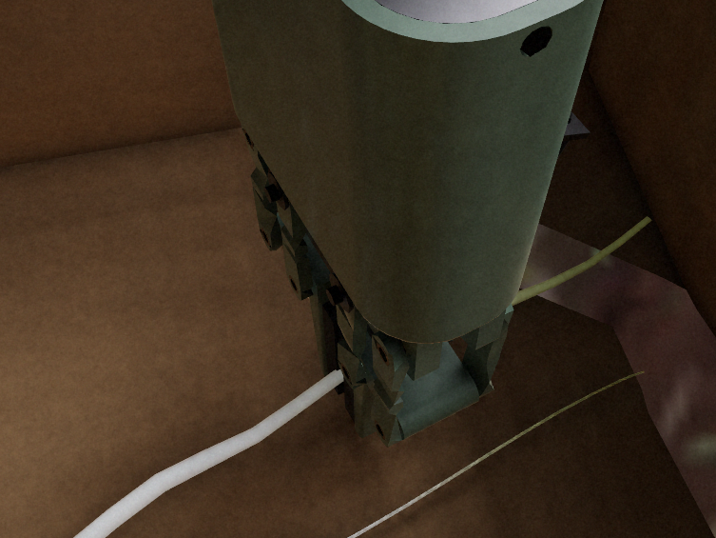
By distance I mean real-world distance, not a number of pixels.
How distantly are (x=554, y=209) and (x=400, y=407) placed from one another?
0.18m

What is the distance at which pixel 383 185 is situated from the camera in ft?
0.55

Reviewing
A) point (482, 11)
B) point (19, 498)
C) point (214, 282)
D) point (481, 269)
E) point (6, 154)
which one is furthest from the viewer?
point (6, 154)

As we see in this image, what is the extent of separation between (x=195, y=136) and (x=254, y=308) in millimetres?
92

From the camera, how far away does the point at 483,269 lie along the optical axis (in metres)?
0.19

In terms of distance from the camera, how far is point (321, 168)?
0.625 ft

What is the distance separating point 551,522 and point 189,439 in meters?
0.13

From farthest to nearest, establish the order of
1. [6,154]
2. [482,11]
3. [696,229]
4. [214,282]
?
[6,154] → [214,282] → [696,229] → [482,11]

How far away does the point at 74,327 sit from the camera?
0.38m

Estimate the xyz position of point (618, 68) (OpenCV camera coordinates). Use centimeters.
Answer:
(10.8, -8.3, 41.0)

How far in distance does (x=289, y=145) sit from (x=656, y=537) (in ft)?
0.68

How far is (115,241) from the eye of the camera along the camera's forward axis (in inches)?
15.71

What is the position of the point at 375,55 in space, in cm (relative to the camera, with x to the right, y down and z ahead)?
(0.2, -3.1, 14.2)

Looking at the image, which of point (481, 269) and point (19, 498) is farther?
point (19, 498)

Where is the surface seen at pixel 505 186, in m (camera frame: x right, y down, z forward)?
(0.025, -0.014, 0.169)

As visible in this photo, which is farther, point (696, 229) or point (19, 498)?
point (696, 229)

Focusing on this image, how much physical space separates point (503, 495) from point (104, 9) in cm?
22.6

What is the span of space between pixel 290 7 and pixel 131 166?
0.886ft

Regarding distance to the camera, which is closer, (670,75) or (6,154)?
(670,75)

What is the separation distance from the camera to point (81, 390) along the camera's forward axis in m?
0.36

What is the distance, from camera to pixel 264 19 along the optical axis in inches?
7.14

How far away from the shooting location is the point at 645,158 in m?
0.40

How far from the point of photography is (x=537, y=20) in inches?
5.37
